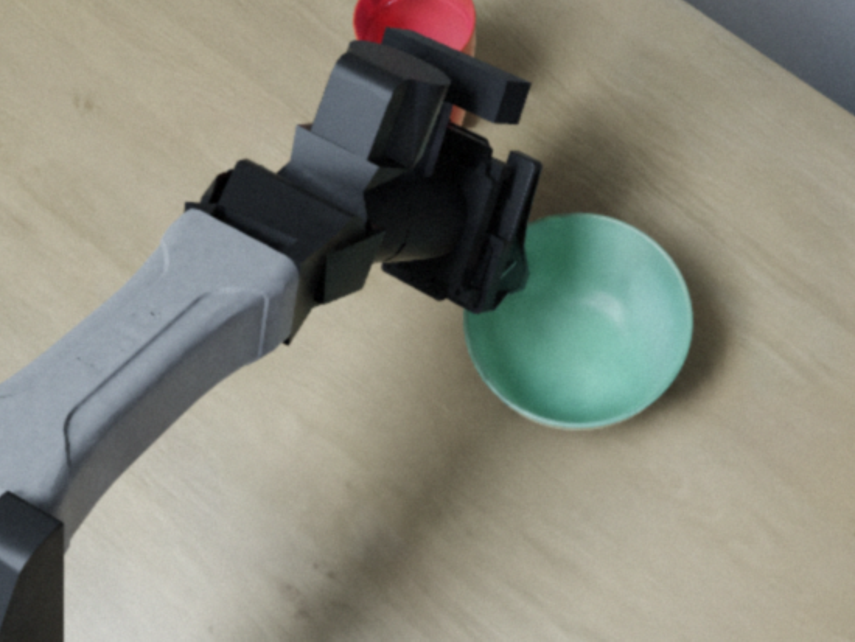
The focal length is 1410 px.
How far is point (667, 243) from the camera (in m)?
1.02
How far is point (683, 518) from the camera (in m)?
0.95
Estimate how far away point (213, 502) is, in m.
0.94
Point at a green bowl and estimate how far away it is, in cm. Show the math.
Position in the image: (572, 314)
Edges: (517, 411), (650, 237)
Size in pixels = √((650 - 517)² + (411 - 237)²) = 219 px
Actual size ≈ 14.6 cm
Distance from the camera = focal length × actual size / size in pixels = 1410 × 14.6 / 219 = 94.0 cm
